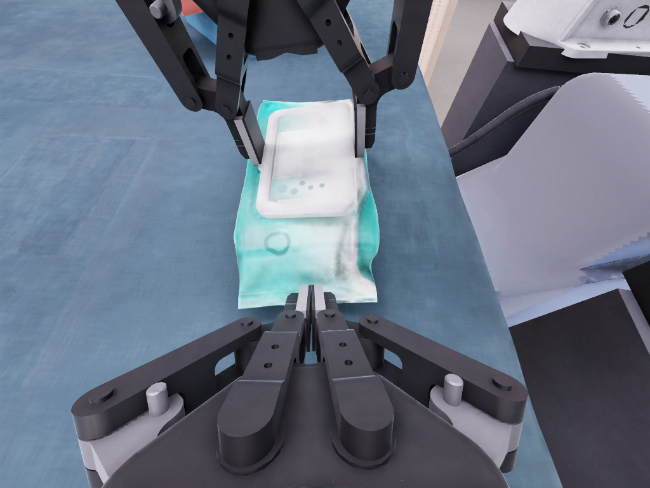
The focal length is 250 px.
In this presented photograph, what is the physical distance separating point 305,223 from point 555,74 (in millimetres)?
486

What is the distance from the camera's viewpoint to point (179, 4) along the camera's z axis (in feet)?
0.394

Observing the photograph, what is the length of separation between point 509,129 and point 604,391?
43.8cm

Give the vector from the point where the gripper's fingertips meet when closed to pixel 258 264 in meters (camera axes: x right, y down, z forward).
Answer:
(-0.033, -0.024, 0.003)

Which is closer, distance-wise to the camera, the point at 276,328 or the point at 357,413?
the point at 357,413

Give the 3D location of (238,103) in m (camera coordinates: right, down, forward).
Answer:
(-0.050, -0.081, 0.146)

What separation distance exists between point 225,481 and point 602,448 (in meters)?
0.285

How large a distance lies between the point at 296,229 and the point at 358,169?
6.9cm

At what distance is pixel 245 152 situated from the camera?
0.178 metres

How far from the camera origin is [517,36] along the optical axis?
0.377m

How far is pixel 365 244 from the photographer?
6.39 inches

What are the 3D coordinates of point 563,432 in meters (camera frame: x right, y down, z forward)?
(0.206, 0.162, 0.218)

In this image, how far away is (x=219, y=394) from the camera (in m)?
0.071

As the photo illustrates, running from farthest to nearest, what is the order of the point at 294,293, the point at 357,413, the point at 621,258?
the point at 621,258 → the point at 294,293 → the point at 357,413

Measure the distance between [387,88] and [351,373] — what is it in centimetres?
14.5

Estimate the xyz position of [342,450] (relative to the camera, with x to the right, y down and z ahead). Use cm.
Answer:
(0.4, 4.4, 5.5)

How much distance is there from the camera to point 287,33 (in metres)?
0.118

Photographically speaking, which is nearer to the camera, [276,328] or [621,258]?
[276,328]

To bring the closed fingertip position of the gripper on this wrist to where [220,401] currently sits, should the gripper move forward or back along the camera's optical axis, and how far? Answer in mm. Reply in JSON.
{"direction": "back", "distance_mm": 84}

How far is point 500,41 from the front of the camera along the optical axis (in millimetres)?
411

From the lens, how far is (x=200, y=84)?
0.475 ft

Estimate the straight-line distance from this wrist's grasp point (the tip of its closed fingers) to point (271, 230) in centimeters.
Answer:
5.2

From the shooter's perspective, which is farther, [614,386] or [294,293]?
[614,386]

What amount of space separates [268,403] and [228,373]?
0.058 metres

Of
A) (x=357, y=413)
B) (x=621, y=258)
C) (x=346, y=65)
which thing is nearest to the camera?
(x=357, y=413)

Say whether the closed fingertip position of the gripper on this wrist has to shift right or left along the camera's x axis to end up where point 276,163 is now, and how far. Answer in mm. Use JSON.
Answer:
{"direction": "left", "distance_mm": 26}

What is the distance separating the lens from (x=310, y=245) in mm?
159
